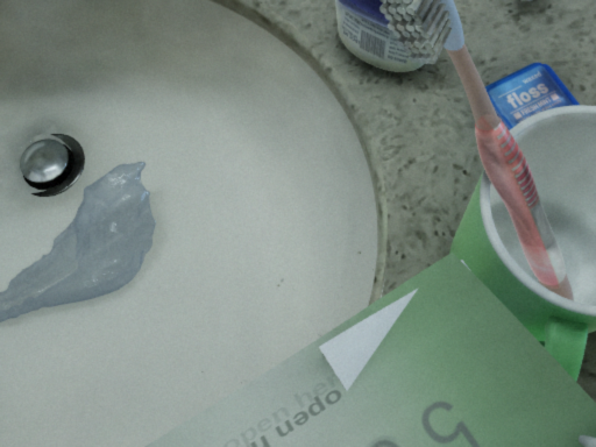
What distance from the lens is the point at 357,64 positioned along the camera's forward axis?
0.349 metres

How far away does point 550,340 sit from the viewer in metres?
0.225

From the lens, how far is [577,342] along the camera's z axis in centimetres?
22.3

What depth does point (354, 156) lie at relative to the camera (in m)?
0.381

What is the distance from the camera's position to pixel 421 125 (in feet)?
1.101

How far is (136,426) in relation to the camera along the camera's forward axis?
40.1 cm

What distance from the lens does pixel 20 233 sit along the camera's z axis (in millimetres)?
474

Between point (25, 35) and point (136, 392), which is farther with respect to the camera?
point (25, 35)

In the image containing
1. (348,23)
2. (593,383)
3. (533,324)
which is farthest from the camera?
(348,23)

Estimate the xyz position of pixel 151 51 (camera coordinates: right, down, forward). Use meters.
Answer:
(-0.105, -0.123, 0.479)

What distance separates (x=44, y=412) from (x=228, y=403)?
0.274 m

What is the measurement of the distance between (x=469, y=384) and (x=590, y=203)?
0.149m

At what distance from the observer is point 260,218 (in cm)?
44.4

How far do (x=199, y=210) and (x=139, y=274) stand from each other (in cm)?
6.0

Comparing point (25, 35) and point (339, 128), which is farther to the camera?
point (25, 35)

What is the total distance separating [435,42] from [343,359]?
3.46 inches

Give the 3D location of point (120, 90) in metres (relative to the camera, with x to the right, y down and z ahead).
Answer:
(-0.133, -0.100, 0.501)
